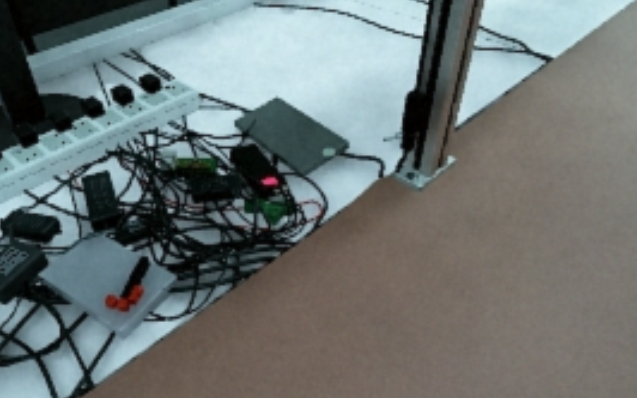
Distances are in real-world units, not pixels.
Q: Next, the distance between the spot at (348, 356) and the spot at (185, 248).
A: 20.5 cm
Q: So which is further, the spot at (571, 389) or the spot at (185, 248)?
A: The spot at (185, 248)
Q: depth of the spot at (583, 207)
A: 62.4 cm
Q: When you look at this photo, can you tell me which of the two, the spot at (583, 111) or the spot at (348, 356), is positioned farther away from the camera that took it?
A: The spot at (583, 111)
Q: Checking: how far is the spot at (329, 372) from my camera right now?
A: 44.3 cm
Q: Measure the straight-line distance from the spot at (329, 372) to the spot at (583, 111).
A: 58.3 cm
